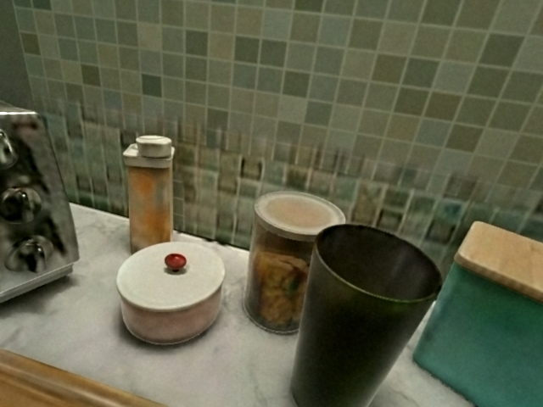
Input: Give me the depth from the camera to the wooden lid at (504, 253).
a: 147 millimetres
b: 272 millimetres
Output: b: 272 millimetres
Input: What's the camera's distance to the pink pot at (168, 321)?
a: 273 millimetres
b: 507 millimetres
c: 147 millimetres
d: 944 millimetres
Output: a: 273 millimetres
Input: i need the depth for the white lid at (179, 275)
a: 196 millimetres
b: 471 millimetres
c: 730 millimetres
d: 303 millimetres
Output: d: 303 millimetres
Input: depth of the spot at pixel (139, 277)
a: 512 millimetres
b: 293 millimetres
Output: b: 293 millimetres
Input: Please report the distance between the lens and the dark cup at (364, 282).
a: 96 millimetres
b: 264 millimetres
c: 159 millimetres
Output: b: 264 millimetres
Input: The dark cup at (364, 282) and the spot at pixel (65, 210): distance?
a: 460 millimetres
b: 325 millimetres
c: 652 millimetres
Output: b: 325 millimetres
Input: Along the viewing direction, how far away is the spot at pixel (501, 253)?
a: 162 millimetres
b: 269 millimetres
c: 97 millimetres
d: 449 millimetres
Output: b: 269 millimetres
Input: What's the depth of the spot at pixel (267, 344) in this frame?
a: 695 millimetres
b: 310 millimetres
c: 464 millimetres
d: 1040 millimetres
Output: b: 310 millimetres
